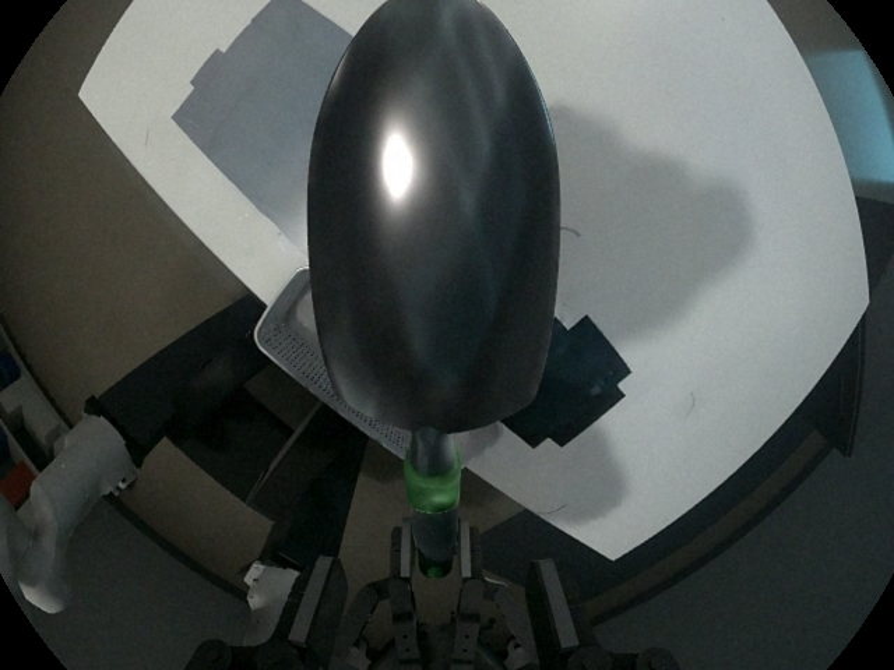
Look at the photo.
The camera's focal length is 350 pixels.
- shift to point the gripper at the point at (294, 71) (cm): 14 to the left, 29 up
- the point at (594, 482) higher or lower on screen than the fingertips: higher
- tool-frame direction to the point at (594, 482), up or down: down
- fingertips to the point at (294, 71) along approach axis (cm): 22
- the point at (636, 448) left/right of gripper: right
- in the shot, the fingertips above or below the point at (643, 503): below
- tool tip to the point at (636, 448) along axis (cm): 29
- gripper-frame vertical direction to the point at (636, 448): down
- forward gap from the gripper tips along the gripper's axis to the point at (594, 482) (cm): 30
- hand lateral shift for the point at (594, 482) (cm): 22 to the right
